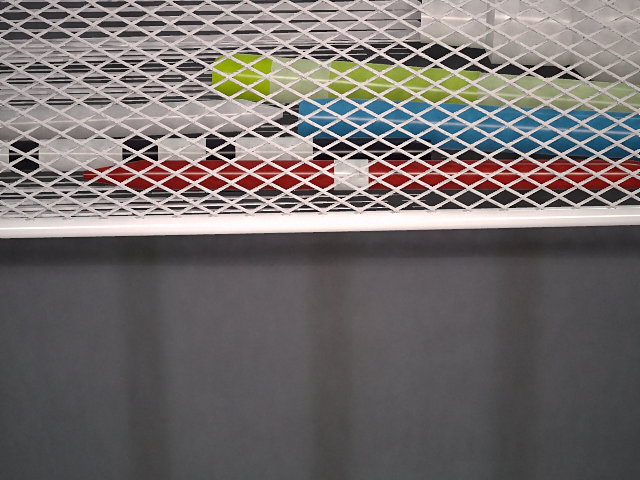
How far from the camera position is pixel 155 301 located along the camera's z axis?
68.3 cm

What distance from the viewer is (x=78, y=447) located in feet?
2.319

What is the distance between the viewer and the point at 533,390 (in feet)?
2.308

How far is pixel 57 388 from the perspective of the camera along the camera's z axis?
2.284 feet

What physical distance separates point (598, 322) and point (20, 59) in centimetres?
21.2

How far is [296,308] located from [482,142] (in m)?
0.166

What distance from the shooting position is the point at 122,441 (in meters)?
0.706

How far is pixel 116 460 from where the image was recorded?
2.328 feet

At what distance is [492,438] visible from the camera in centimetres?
71.1

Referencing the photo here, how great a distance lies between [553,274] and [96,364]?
0.141 meters

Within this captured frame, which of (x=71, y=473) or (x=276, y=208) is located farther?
(x=71, y=473)

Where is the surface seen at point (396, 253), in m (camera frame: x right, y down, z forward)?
(0.023, 0.004, 0.678)

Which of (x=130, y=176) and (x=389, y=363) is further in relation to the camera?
(x=389, y=363)

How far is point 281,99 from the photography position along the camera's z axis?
1.806 ft

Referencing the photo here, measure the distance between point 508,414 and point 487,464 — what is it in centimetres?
1.9

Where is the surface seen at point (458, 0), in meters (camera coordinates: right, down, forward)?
(0.034, -0.058, 0.553)

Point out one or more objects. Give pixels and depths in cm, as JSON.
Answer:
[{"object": "white mesh basket", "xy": [287, 225], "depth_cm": 51.9}]
